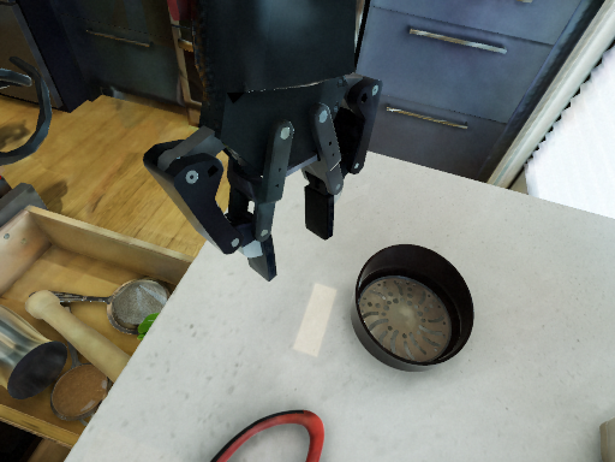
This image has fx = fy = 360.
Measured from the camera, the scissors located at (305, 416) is 21.2 cm away.
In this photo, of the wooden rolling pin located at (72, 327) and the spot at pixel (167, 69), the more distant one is the spot at pixel (167, 69).
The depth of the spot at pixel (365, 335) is 24.3 cm.
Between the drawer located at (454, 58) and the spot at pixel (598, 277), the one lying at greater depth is the drawer located at (454, 58).
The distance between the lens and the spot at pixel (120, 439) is 20.8 cm.
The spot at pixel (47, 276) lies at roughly 60.7 cm from the camera.
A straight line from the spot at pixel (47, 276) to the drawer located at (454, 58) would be 140.4 cm long.
